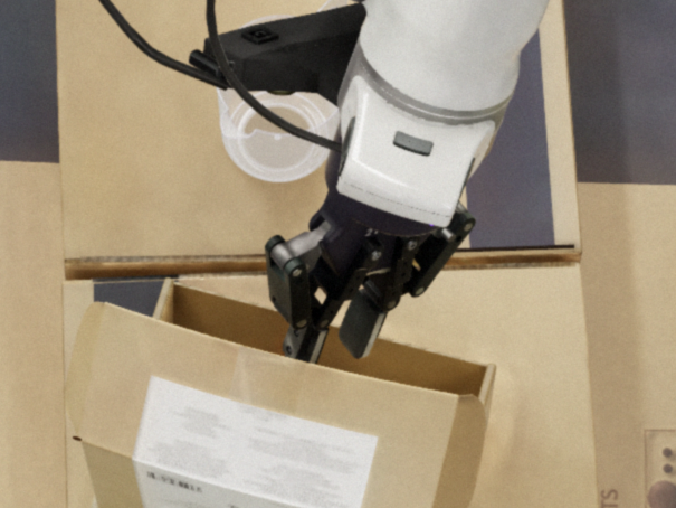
From where the picture was taken, the small brown cardboard box at <251, 426> is about 2.48 m away.
The actual distance between the spot at pixel <668, 231> and the small brown cardboard box at <251, 426> is close to 0.55 m.
The picture puts the spot at pixel <606, 212> at a depth of 2.96 m.
The range from the camera to the spot at pixel <449, 364> is 2.71 m.
Relative to the camera, the spot at pixel <386, 293> sits at a depth of 2.59 m.
Of the pair the spot at pixel <584, 109> and the spot at pixel <390, 454>, the one farther out is the spot at pixel <584, 109>.
From the camera's viewpoint, the farther of the spot at pixel <447, 56> and the spot at pixel <668, 231> is the spot at pixel <668, 231>.
